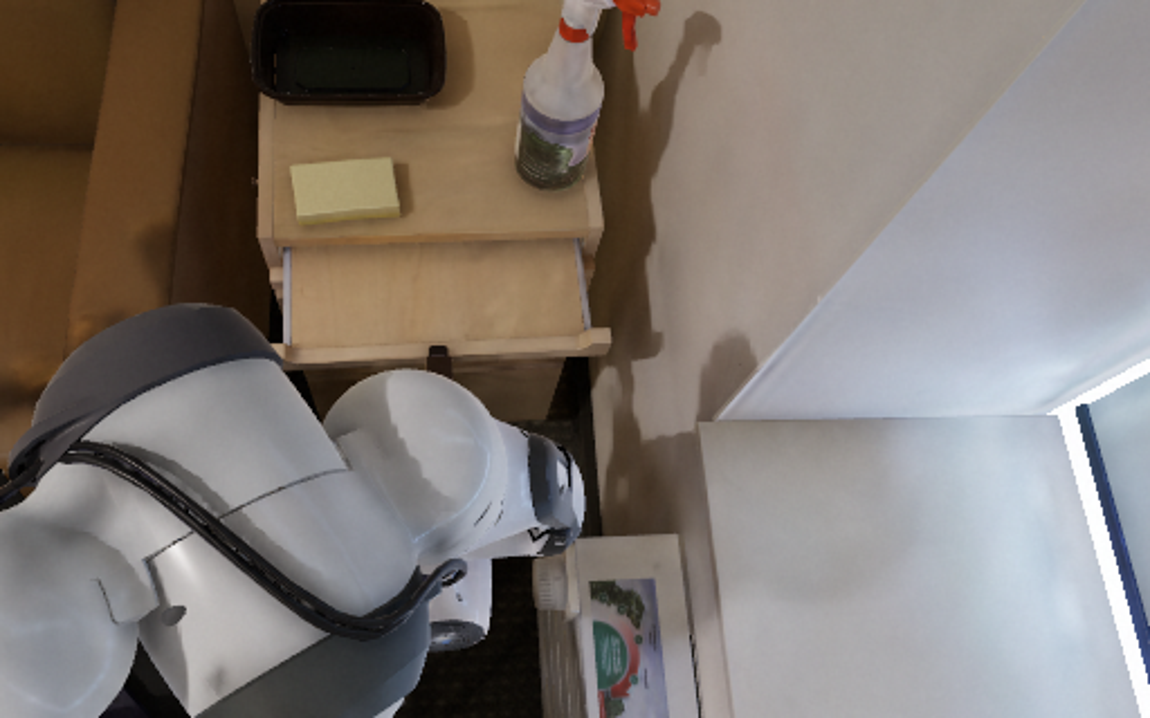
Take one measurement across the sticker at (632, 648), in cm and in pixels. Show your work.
Actual size ≈ 7.6 cm
Opposite edges: (595, 652), (662, 646)
Size in pixels = √((662 − 595)² + (652 − 646)²) = 67 px
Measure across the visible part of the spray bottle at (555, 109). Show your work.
Actual size ≈ 8.3 cm
Opposite edges: (521, 101), (596, 120)
Size in pixels = √((596 − 521)² + (120 − 101)²) = 77 px
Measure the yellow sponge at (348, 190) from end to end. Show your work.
Actual size ≈ 11.0 cm
Opposite edges: (294, 195), (394, 186)
Size in pixels = √((394 − 294)² + (195 − 186)²) = 100 px
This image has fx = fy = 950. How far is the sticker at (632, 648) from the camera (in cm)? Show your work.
Distance = focal length × actual size / size in pixels = 950 × 7.6 / 67 = 107.8 cm
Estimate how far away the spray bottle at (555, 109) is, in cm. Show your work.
Distance = focal length × actual size / size in pixels = 950 × 8.3 / 77 = 102.4 cm
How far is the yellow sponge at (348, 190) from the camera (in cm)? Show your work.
Distance = focal length × actual size / size in pixels = 950 × 11.0 / 100 = 104.5 cm
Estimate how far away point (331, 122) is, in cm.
112.0
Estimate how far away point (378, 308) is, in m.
1.080
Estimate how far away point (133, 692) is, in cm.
85.6
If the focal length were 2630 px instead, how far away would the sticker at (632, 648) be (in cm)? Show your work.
Distance = focal length × actual size / size in pixels = 2630 × 7.6 / 67 = 298.3 cm
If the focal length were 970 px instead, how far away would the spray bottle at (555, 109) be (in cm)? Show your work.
Distance = focal length × actual size / size in pixels = 970 × 8.3 / 77 = 104.6 cm
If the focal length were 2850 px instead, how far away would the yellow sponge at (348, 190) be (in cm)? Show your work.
Distance = focal length × actual size / size in pixels = 2850 × 11.0 / 100 = 313.5 cm
